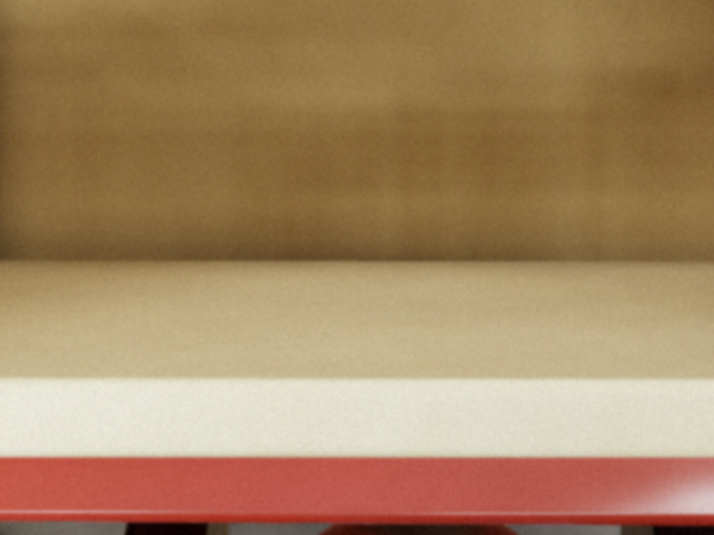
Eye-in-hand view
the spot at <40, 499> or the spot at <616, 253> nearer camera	the spot at <40, 499>
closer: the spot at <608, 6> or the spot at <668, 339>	the spot at <668, 339>
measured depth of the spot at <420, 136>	7 in
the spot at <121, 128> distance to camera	7 in
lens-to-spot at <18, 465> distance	4 in
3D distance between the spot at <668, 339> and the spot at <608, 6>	3 in
